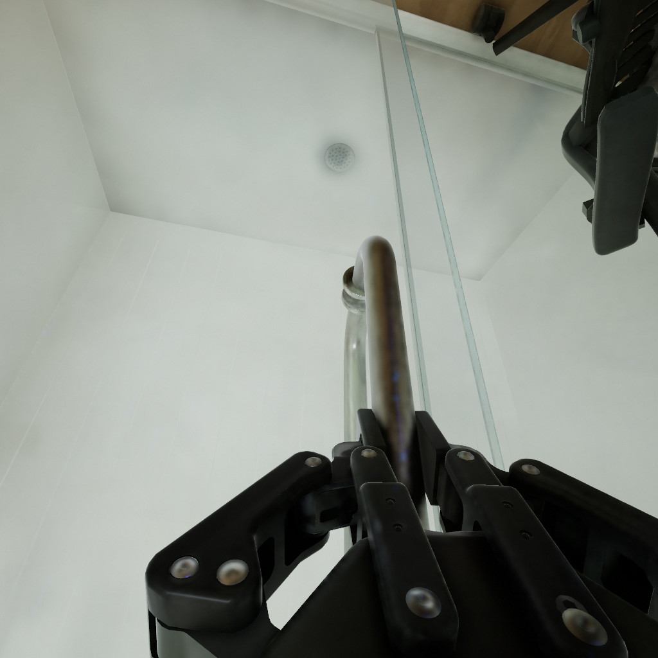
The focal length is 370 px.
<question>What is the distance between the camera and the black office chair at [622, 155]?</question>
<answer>409 mm.</answer>
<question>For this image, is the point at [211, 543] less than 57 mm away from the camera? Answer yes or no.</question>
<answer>No.</answer>
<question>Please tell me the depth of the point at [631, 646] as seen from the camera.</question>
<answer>64 mm.</answer>
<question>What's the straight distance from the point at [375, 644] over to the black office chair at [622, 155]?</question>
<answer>532 mm.</answer>
